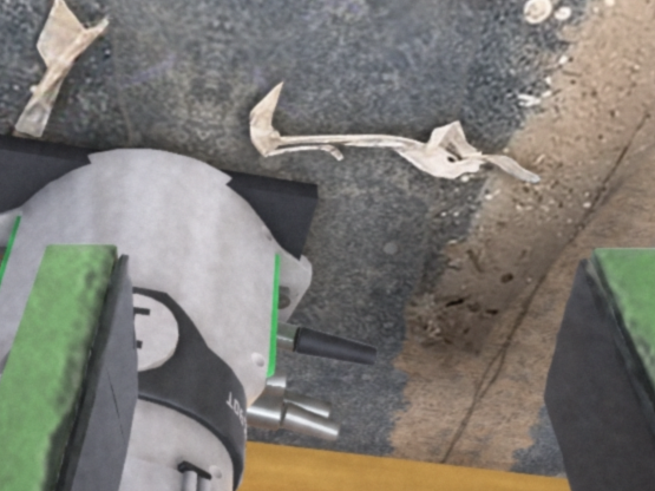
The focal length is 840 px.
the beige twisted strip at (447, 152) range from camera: 43.5 centimetres
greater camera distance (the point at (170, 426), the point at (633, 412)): The point at (170, 426)
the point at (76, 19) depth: 37.8 centimetres
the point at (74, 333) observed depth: 7.3 centimetres
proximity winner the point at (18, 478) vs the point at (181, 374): The point at (18, 478)
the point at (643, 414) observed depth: 6.9 centimetres
